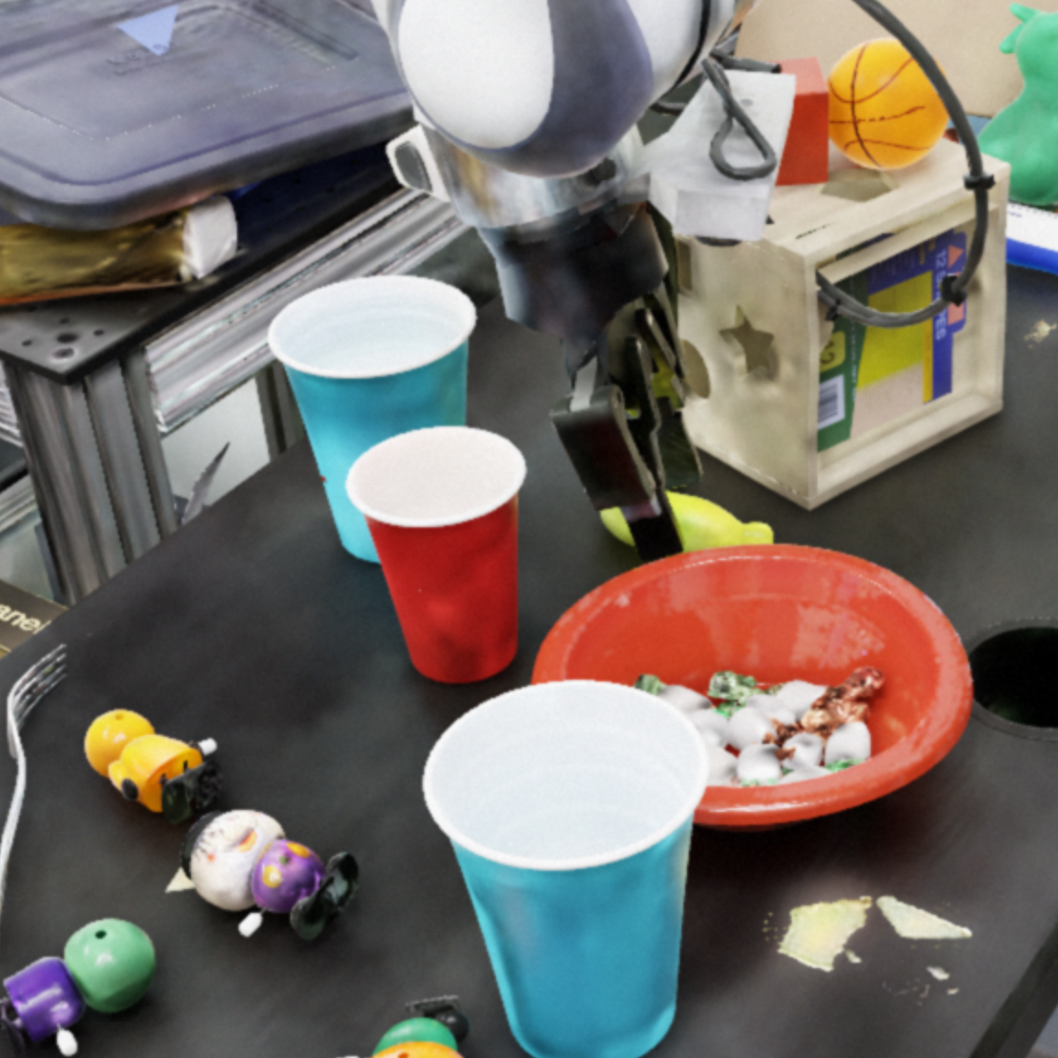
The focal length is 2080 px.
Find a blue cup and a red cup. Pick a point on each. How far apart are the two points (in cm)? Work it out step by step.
Blue cup: pixel (559, 862), depth ~ 66.1 cm
Red cup: pixel (425, 544), depth ~ 87.4 cm
Difference in the image plane ~ 12.5 cm
Depth difference = 87.4 - 66.1 = 21.3 cm
Straight-line distance = sqrt(difference in the image plane**2 + depth difference**2) = sqrt(12.5**2 + 21.3**2) = 24.7 cm
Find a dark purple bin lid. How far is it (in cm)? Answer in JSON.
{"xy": [2, 32], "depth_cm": 118.3}
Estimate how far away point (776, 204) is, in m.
1.00
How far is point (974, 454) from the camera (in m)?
1.07
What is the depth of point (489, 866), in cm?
67.7
